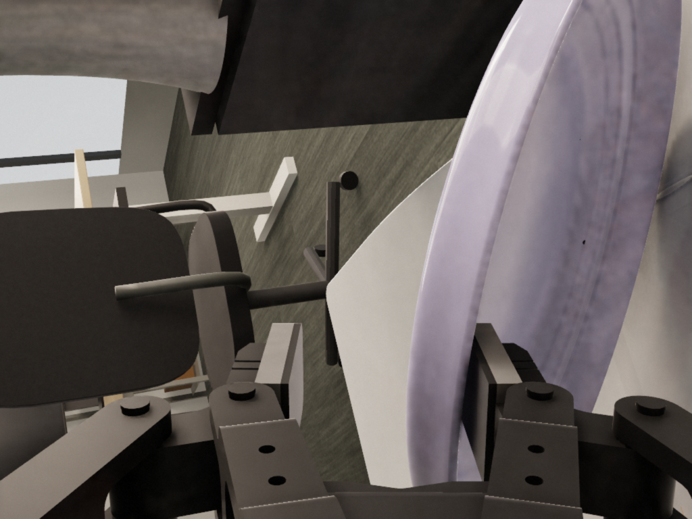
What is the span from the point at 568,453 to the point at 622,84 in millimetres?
207

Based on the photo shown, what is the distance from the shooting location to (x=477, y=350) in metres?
0.175

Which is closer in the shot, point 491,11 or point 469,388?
point 469,388

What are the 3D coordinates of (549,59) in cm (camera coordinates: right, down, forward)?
(4.2, -4.1, 17.1)

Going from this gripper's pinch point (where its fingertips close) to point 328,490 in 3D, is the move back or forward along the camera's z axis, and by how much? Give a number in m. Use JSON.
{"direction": "back", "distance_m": 0.068}

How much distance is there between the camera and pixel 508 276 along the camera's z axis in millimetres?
266

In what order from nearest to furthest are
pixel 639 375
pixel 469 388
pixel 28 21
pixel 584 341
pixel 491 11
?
pixel 469 388 < pixel 584 341 < pixel 639 375 < pixel 28 21 < pixel 491 11

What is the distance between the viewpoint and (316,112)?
53.6cm

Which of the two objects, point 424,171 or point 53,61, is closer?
point 53,61

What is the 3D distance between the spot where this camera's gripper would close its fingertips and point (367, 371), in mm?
465

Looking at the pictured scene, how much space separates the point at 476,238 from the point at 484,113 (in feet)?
0.091

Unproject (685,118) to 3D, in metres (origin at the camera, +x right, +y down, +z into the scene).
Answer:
(0.128, -0.053, 0.313)

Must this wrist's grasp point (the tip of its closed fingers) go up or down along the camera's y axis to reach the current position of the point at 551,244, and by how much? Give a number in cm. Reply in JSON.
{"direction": "up", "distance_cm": 3.1}

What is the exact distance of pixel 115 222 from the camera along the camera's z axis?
2.049 metres

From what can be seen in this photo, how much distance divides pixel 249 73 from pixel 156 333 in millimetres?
1610

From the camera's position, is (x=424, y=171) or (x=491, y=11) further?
(x=424, y=171)

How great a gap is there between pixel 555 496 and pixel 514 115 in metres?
0.086

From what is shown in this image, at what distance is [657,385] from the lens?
1.135 ft

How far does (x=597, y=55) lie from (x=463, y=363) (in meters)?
0.152

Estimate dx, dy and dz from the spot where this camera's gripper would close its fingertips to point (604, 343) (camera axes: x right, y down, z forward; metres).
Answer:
(0.095, 0.008, 0.141)

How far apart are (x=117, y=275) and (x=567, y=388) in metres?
1.803

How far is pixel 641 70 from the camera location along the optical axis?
0.297m

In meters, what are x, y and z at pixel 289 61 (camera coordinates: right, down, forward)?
(-0.032, -0.113, 0.475)

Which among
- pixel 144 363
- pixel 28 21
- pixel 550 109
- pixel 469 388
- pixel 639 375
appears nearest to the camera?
pixel 469 388

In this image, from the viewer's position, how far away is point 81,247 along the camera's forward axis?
199.1 centimetres

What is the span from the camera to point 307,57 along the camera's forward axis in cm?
47.5

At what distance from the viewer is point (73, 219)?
200.4 centimetres
